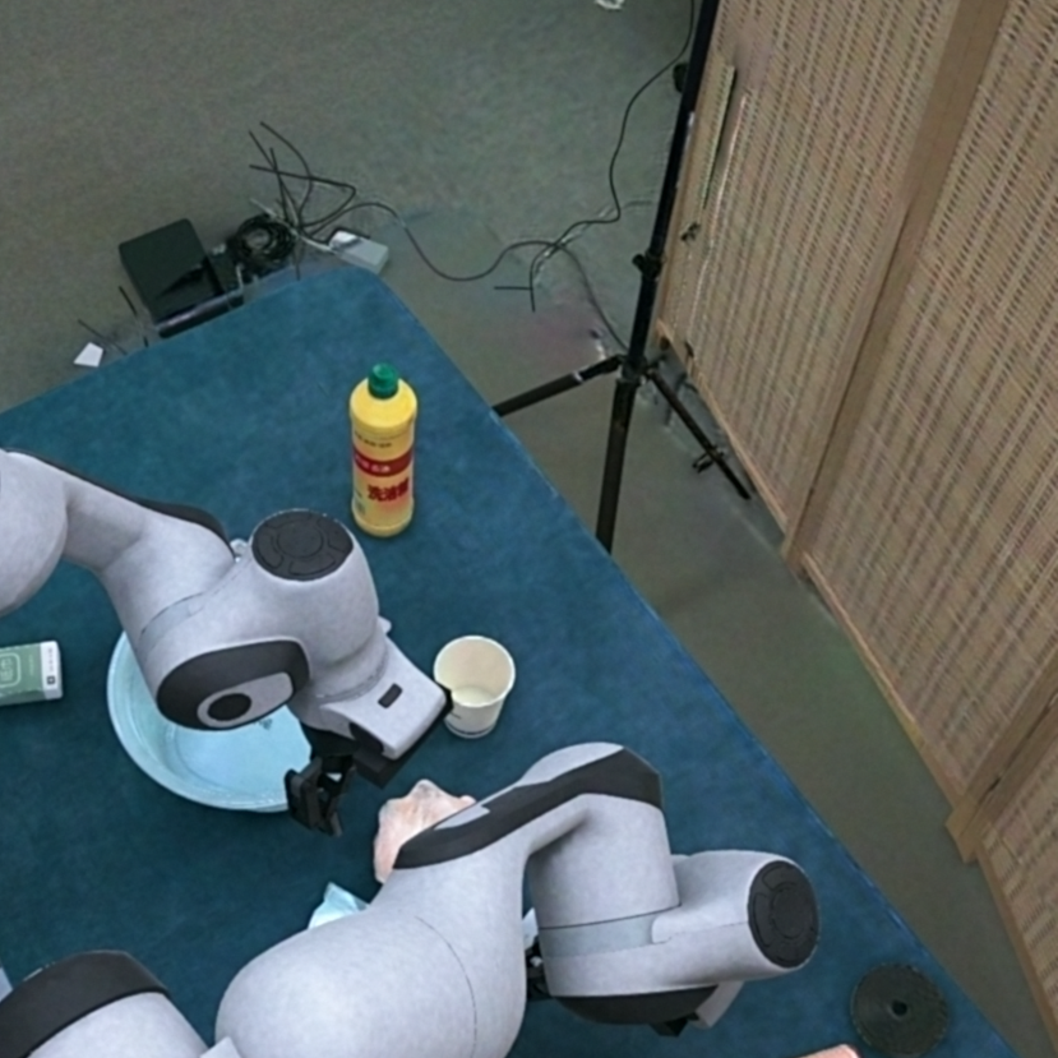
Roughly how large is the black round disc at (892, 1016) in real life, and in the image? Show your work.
Physical size ≈ 8.3 cm
Opposite edges: (866, 1043), (931, 979)
Size in pixels = √((931 − 866)² + (1043 − 979)²) = 91 px
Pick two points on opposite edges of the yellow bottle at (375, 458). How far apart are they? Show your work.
Physical size ≈ 5.9 cm
Opposite edges: (353, 458), (413, 458)
Size in pixels = 413 − 353 = 60 px
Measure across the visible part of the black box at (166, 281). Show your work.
Physical size ≈ 13.9 cm
Opposite edges: (138, 296), (209, 260)
Size in pixels = √((209 − 138)² + (296 − 260)²) = 80 px
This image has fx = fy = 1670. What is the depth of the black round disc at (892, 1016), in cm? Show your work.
Depth = focal length × physical size / size in pixels = 1670 × 8.3 / 91 = 152.3 cm
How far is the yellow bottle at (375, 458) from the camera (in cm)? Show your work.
Depth = focal length × physical size / size in pixels = 1670 × 5.9 / 60 = 164.2 cm
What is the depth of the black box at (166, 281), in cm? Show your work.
Depth = focal length × physical size / size in pixels = 1670 × 13.9 / 80 = 290.2 cm
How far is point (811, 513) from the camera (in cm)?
248.4
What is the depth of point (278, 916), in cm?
150.8
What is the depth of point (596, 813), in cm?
106.8
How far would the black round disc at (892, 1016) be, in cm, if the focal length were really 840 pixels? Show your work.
Depth = focal length × physical size / size in pixels = 840 × 8.3 / 91 = 76.6 cm
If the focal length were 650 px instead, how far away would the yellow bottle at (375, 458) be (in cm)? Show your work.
Depth = focal length × physical size / size in pixels = 650 × 5.9 / 60 = 63.9 cm
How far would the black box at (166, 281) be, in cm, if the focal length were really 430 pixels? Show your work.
Depth = focal length × physical size / size in pixels = 430 × 13.9 / 80 = 74.7 cm
